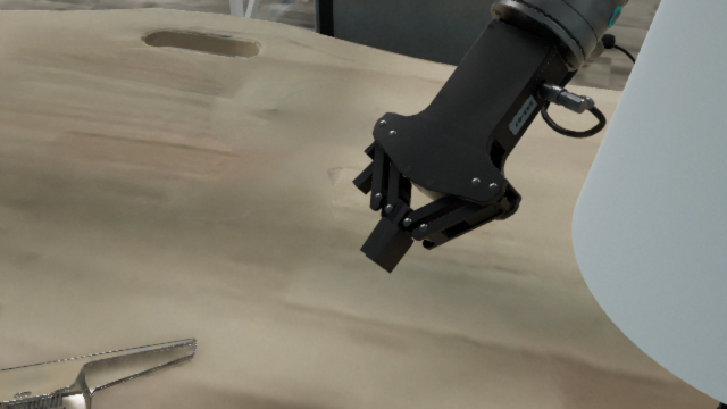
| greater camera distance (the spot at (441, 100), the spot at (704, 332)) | The spot at (441, 100). |
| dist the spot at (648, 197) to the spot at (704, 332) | 1.6 inches. |
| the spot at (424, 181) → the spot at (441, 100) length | 1.8 inches. |
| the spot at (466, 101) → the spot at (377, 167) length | 2.3 inches. |
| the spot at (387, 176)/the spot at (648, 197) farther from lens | The spot at (387, 176). |
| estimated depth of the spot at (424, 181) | 17.7 inches. |
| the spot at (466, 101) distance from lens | 18.0 inches. |
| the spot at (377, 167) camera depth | 18.6 inches. |
